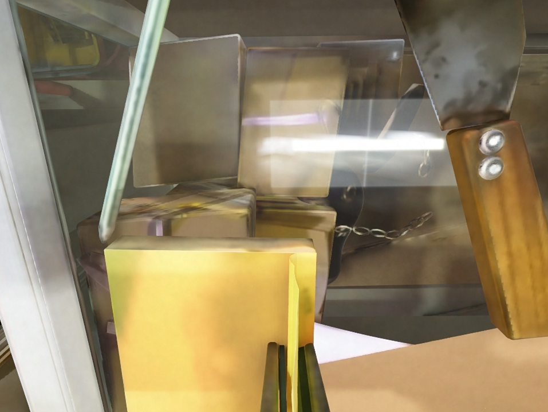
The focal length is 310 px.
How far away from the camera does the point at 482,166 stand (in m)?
0.152

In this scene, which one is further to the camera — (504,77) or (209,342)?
(504,77)

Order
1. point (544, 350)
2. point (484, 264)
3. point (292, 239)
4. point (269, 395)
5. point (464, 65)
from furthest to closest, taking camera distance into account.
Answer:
1. point (544, 350)
2. point (484, 264)
3. point (464, 65)
4. point (292, 239)
5. point (269, 395)

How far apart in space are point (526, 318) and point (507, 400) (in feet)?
0.290

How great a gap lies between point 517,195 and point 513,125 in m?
0.036

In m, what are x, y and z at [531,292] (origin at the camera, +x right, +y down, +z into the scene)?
(0.146, 0.049, 0.175)

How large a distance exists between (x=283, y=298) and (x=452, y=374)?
17.6cm

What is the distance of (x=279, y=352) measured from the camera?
5.00 inches

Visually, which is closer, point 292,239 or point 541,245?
point 292,239

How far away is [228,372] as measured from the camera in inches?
5.14

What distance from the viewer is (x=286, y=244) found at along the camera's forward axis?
11.9 cm

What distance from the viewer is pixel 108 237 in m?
0.182

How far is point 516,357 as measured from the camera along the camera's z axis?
0.695ft

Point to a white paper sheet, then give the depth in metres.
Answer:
[357, 345], 0.211 metres

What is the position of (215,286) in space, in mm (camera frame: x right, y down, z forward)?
(-23, 31, 118)

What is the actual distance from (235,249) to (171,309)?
3.6 cm

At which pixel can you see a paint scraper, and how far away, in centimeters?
(529, 300), 17.7 centimeters

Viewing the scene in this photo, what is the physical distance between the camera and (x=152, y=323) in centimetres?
12.3

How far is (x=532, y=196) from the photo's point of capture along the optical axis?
0.517 ft

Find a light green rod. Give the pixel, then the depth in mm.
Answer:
[133, 116], 152 mm
